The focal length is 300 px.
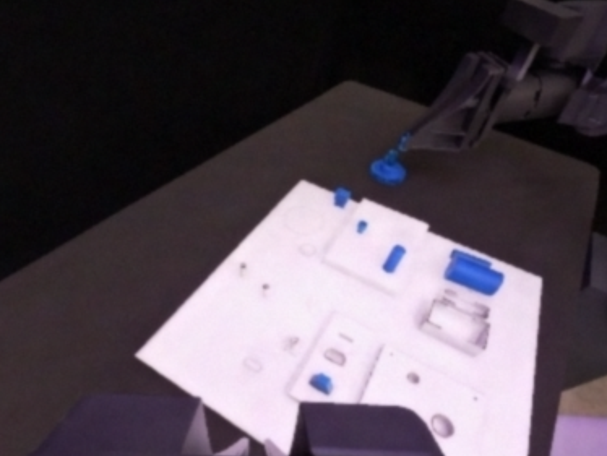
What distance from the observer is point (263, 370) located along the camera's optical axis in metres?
0.293

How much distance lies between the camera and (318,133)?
698mm

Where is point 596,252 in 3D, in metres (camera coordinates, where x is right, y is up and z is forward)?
(0.451, -0.054, 0.535)

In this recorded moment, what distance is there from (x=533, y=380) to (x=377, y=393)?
18.5cm

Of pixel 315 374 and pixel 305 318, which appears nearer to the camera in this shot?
pixel 315 374

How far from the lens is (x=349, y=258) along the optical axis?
0.415m

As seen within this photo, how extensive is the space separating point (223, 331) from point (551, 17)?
0.487 meters

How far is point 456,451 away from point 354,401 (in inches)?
3.86

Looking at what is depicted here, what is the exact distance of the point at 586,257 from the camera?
1.764ft

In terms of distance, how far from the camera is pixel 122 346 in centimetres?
29.3

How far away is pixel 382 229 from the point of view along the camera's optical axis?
0.469 meters

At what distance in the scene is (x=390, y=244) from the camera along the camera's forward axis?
0.448 meters

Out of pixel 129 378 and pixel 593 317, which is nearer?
pixel 129 378

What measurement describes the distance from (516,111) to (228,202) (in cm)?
41.7

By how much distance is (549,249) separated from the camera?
522 millimetres

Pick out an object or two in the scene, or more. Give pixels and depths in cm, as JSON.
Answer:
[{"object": "thick blue cylinder", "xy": [469, 273], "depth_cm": 40.7}]

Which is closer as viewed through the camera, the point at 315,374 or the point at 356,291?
the point at 315,374

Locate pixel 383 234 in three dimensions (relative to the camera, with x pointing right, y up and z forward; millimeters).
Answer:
(109, -20, 461)
